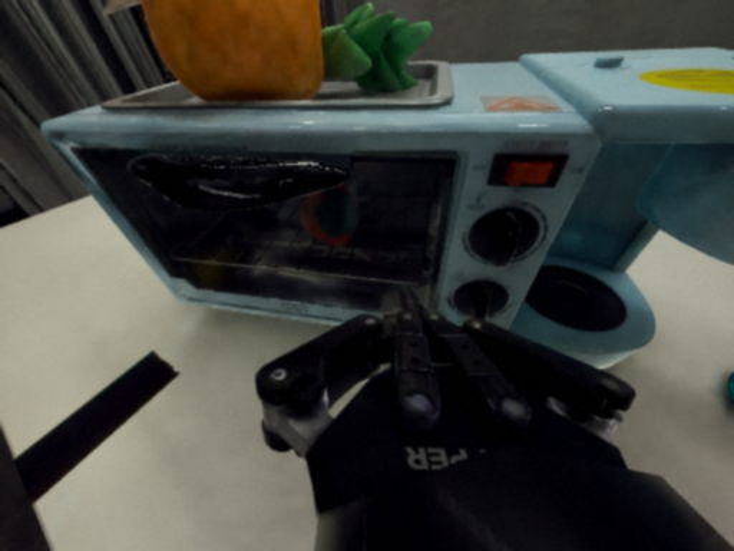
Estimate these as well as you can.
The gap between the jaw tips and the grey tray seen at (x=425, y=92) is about 0.158 meters.
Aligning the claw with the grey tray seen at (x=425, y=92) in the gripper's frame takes 0.022 meters right and 0.133 meters up.
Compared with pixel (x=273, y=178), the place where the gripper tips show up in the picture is lower.
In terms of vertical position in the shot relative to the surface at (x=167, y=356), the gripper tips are further up.
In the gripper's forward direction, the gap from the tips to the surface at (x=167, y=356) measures 0.078 meters.
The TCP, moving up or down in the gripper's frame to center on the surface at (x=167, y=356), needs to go 0.098 meters down.
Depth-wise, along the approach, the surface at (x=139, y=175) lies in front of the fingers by 0.009 meters.
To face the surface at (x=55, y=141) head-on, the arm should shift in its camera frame up.
